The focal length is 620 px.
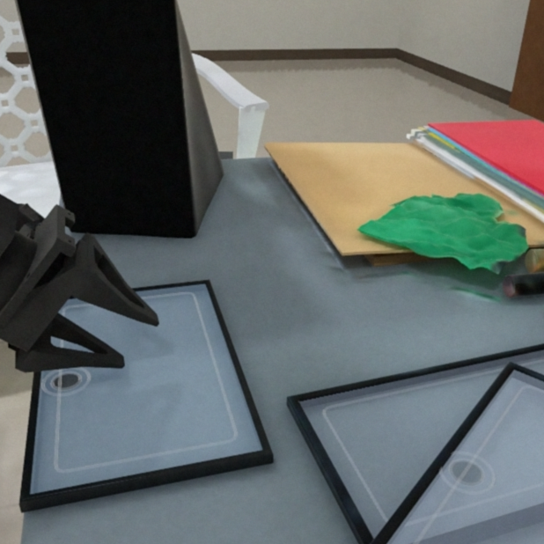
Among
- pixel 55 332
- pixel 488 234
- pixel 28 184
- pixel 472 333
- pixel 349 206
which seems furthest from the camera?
pixel 28 184

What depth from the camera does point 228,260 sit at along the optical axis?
0.650 m

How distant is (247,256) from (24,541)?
370 millimetres

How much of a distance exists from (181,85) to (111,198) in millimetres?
145

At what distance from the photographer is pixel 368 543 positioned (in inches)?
13.09

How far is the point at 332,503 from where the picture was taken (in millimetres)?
370

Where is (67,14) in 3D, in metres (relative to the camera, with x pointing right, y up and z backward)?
(-0.184, 0.232, -0.566)

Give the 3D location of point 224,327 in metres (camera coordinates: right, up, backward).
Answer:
(-0.039, -0.046, -0.519)

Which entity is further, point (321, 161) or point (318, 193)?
point (321, 161)

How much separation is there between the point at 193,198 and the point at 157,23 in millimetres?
181

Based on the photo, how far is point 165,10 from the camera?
58.1cm

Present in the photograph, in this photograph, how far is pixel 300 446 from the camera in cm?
41.1

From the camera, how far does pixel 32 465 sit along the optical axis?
38.3 centimetres

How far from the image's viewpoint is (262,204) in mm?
787

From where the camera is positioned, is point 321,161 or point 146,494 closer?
point 146,494

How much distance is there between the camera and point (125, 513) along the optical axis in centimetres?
36.3

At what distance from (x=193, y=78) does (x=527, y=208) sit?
44.4cm
